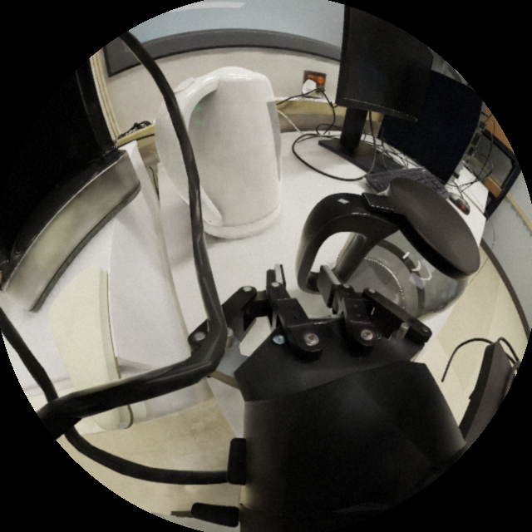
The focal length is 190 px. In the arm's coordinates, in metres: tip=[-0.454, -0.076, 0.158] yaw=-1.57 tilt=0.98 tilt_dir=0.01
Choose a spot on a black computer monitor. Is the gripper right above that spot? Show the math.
Black computer monitor: at (362, 90)
Spot straight below the gripper: (289, 305)
Error right in the image: about 0.164 m
Error up in the image: about 0.373 m
Image right, in the arm's axes = (cos(yaw), sin(yaw)) = (cos(-1.57), sin(-1.57)) = (0.001, -1.000)
Image up, in the arm's axes = (-sin(yaw), cos(yaw)) = (1.000, 0.001)
Move = error right * image right + error up * image up = 0.164 * (0.001, -1.000) + 0.373 * (1.000, 0.001) = (0.373, -0.164) m
New position = tip + move = (-0.454, -0.076) + (0.373, -0.164) = (-0.081, -0.240) m
Length of the move = sqrt(0.373^2 + (-0.164)^2) = 0.407 m
Lined up (within 0.02 m)? 0.407 >= 0.02, so no
